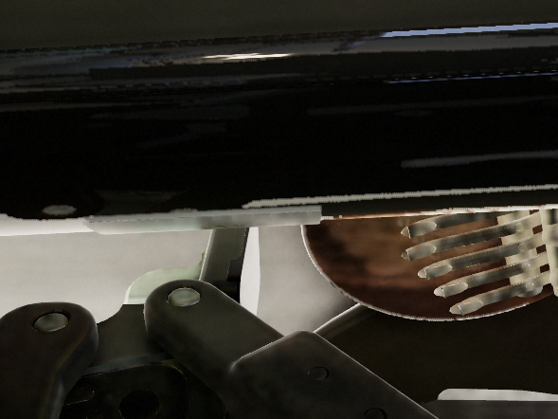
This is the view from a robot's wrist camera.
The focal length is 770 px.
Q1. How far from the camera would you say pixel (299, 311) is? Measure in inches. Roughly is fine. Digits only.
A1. 8

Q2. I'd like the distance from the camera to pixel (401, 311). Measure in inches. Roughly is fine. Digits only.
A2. 7

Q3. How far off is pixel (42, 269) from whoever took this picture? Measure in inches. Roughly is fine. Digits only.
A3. 8

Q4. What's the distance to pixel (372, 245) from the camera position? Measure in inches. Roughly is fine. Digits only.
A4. 6

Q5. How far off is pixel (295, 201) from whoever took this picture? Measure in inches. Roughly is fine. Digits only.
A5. 4

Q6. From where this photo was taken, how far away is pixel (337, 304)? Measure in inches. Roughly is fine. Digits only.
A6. 8

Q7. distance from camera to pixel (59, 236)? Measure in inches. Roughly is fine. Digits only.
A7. 7

